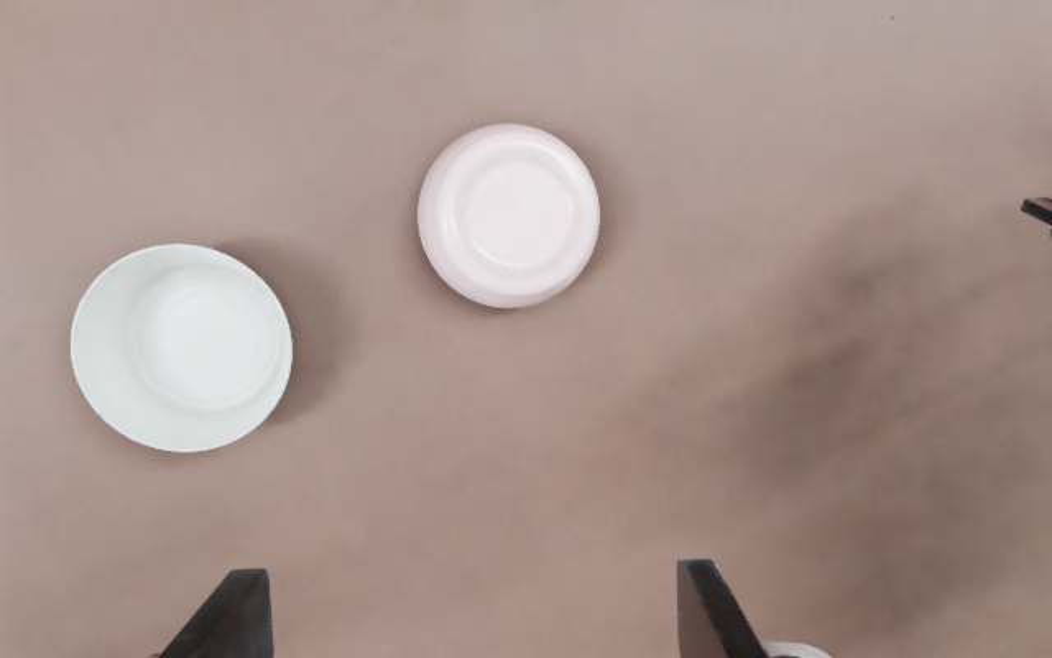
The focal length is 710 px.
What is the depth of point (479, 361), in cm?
47.7
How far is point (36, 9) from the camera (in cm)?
41.6
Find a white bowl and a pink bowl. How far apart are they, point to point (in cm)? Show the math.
White bowl: pixel (166, 385), depth ~ 44.8 cm
Pink bowl: pixel (503, 196), depth ~ 41.9 cm
Offset in the image plane ~ 24.1 cm
Depth offset = 44.8 - 41.9 = 2.9 cm
Straight-line distance = sqrt(offset in the image plane**2 + depth offset**2) = sqrt(24.1**2 + 2.9**2) = 24.3 cm
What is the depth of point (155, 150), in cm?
43.4
